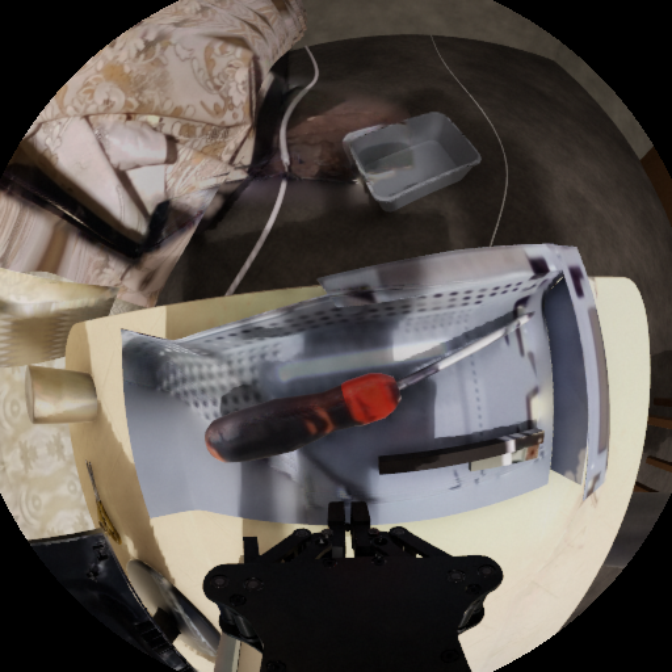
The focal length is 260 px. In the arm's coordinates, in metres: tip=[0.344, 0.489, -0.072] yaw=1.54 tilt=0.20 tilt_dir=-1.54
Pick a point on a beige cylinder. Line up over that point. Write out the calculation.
Beige cylinder: at (68, 402)
Spot straight below the gripper: (352, 499)
Gap right in the picture: about -0.296 m
Gap up in the picture: about 0.026 m
Picture right, in the arm's axes = (cos(yaw), sin(yaw)) = (cos(1.54), sin(1.54)) = (0.031, 1.000)
Picture up, in the arm's axes = (-sin(yaw), cos(yaw)) = (-1.000, 0.031)
Move = gap right * picture right + gap up * picture up = -0.296 * (0.031, 1.000) + 0.026 * (-1.000, 0.031) = (-0.035, -0.295) m
Target = tip + move = (0.344, 0.489) + (-0.035, -0.295) = (0.309, 0.194) m
Length of the move = sqrt((-0.035)^2 + (-0.295)^2) = 0.297 m
Lined up before the move (within 0.02 m)? 0.297 >= 0.02, so no
